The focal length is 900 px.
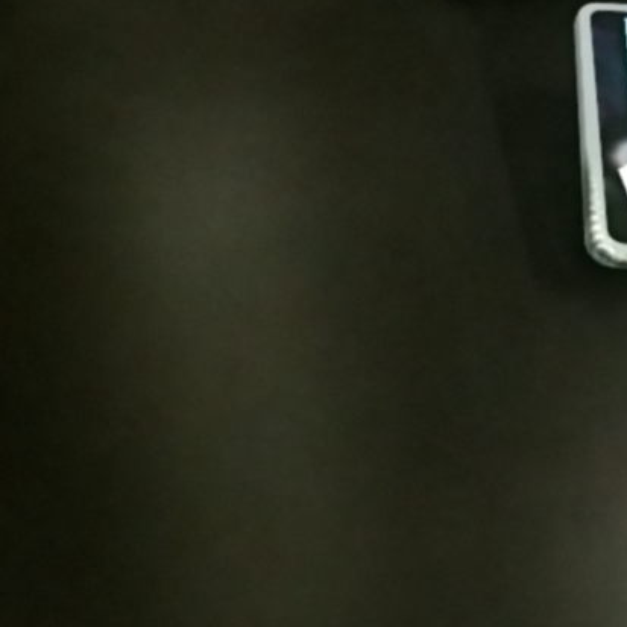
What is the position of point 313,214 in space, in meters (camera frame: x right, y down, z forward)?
(0.000, -0.062, 0.561)

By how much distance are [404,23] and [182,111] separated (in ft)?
0.643

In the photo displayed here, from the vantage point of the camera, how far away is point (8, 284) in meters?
0.517

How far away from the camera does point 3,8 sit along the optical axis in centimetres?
68.9

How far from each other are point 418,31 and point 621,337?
0.302 meters

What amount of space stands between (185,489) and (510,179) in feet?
0.966

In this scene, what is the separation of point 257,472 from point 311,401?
0.050m

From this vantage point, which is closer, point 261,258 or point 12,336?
point 12,336

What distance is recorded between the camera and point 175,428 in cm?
46.4

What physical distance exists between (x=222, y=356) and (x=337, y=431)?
77mm

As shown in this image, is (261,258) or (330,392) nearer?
(330,392)

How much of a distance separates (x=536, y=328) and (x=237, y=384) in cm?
17.1

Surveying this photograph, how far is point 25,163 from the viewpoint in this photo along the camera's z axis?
581 millimetres

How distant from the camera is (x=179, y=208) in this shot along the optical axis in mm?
560

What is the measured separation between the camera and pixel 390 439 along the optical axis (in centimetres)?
46.5

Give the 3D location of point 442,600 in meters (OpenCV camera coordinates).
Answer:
(0.058, 0.129, 0.416)

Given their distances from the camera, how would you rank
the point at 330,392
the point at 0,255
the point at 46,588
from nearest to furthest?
the point at 46,588 < the point at 330,392 < the point at 0,255

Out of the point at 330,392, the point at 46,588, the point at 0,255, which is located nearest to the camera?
the point at 46,588

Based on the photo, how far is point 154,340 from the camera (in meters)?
0.497

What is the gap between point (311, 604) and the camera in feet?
1.352

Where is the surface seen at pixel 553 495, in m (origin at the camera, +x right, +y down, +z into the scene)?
(0.116, 0.088, 0.450)

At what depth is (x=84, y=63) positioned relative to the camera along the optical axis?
649mm
